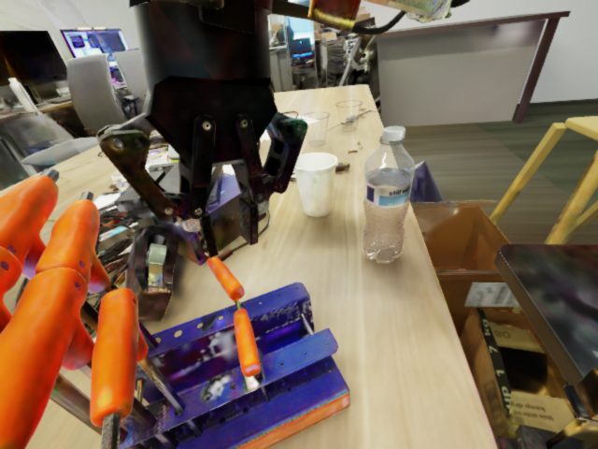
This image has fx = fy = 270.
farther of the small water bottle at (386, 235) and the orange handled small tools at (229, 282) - the small water bottle
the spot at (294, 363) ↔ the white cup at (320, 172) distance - 33.7 centimetres
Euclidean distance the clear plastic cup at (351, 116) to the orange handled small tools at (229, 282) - 86.3 centimetres
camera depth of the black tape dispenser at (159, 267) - 40.1 centimetres
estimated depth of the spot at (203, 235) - 20.3 centimetres
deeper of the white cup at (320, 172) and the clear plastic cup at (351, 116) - the clear plastic cup
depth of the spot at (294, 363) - 22.9 centimetres
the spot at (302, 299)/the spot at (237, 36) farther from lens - the spot at (302, 299)
